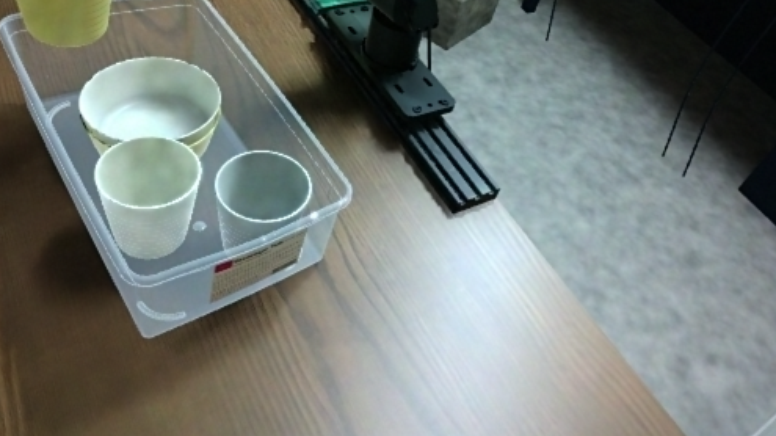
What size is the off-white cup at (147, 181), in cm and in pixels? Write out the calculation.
Real span ≈ 10.1 cm
Opposite edges: (147, 136), (147, 258)
Span in pixels = 258 - 136 = 122 px
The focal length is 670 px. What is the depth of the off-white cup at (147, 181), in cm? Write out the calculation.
Depth = focal length · real span / span in pixels = 670 · 10.1 / 122 = 55.5 cm
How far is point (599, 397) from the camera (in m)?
0.595
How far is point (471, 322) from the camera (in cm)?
61.3
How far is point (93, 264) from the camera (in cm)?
55.1
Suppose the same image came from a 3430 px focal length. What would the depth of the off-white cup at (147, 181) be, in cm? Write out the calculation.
Depth = focal length · real span / span in pixels = 3430 · 10.1 / 122 = 284.0 cm
